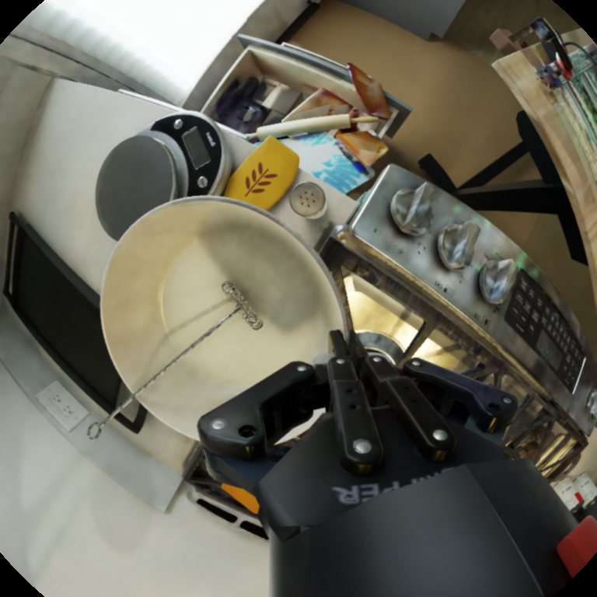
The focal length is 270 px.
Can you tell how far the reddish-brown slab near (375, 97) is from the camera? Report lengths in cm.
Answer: It's roughly 66 cm from the lens.
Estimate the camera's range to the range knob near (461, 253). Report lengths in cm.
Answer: Maybe 24 cm.
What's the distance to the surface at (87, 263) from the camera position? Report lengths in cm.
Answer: 36 cm from the camera.
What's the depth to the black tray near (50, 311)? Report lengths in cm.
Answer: Estimated at 38 cm.
